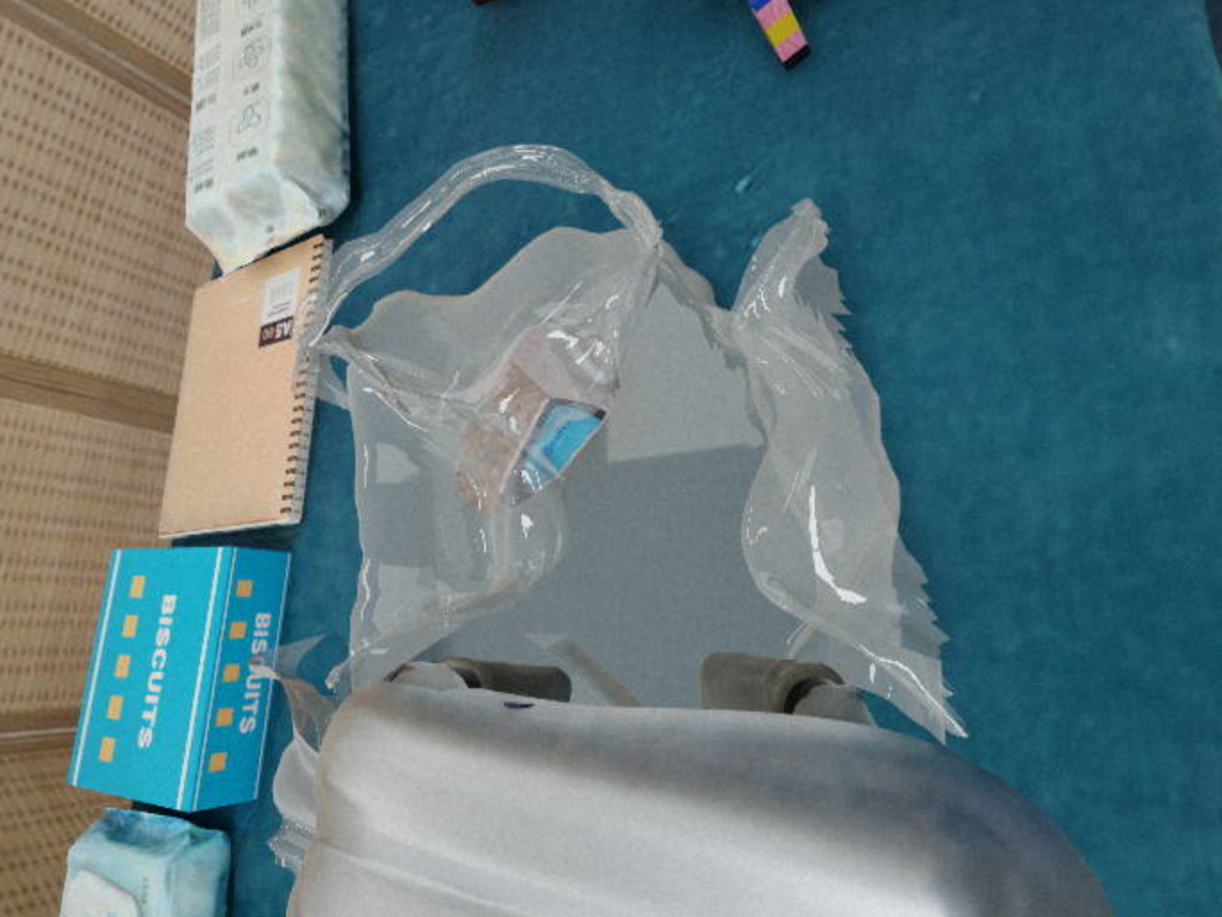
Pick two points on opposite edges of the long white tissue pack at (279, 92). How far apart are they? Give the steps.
Real span ~ 12.5 cm
Edge pixels: (192, 92), (348, 92)
Span in the image = 348 - 192 = 156 px
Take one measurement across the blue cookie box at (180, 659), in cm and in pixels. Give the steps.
Real span ~ 15.9 cm
Edge pixels: (160, 805), (197, 546)
Span in the image = sqrt((197 - 160)**2 + (805 - 546)**2) = 262 px
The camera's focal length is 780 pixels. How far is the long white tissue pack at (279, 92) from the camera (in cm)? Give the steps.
Distance from the camera = focal length * real span / span in the image = 780 * 12.5 / 156 = 62.5 cm
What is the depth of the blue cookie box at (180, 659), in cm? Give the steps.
Distance from the camera = focal length * real span / span in the image = 780 * 15.9 / 262 = 47.3 cm
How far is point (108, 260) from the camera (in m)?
1.195
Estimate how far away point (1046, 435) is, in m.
0.337
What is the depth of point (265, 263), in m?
0.626
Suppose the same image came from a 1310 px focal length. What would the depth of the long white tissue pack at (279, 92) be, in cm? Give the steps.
Distance from the camera = focal length * real span / span in the image = 1310 * 12.5 / 156 = 105.0 cm
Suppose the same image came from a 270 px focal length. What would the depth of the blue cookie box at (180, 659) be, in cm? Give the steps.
Distance from the camera = focal length * real span / span in the image = 270 * 15.9 / 262 = 16.4 cm
